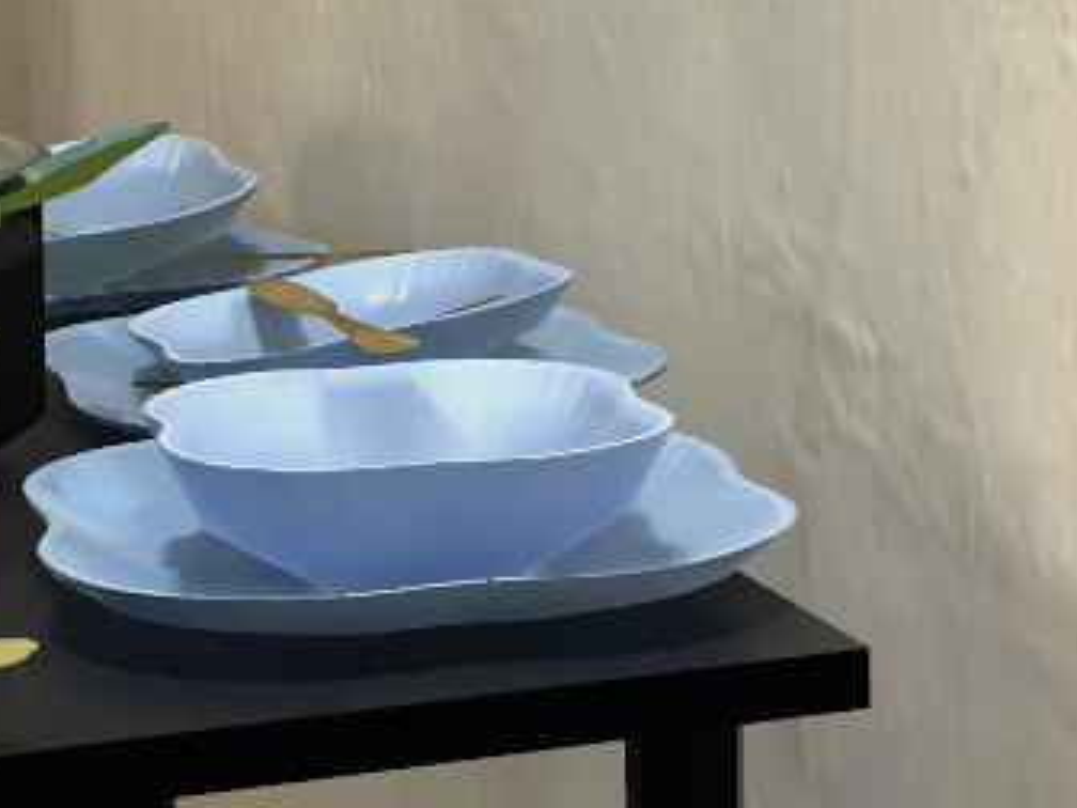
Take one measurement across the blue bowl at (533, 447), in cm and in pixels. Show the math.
Real size ≈ 15.4 cm
Edges: (183, 490), (656, 459)
Size in the image = √((656 - 183)² + (490 - 459)²) = 474 px
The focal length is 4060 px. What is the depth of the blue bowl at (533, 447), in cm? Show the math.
Distance from the camera = focal length · real size / size in the image = 4060 · 15.4 / 474 = 131.9 cm
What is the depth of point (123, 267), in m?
1.882
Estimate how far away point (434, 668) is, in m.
1.273
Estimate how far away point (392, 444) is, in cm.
144.3
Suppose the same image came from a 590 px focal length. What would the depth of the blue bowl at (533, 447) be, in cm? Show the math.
Distance from the camera = focal length · real size / size in the image = 590 · 15.4 / 474 = 19.2 cm
